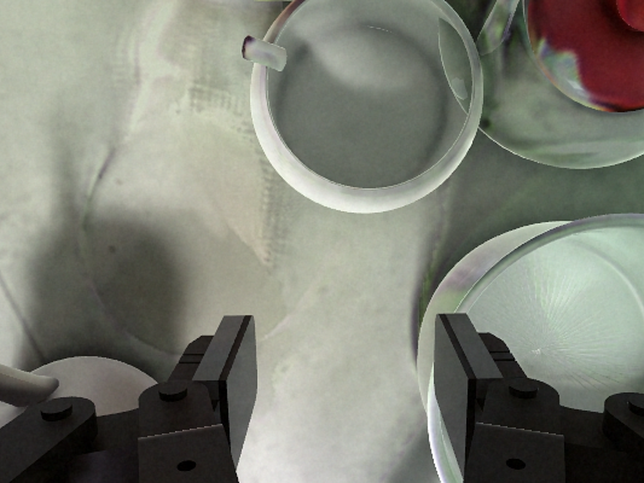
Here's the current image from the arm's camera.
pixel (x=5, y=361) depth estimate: 0.360 metres
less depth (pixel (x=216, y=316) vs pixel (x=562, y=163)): pixel (x=562, y=163)
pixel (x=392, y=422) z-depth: 0.360 metres
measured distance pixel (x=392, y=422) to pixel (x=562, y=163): 0.165 metres
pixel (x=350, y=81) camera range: 0.342 metres
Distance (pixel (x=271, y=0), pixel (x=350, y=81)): 0.060 metres
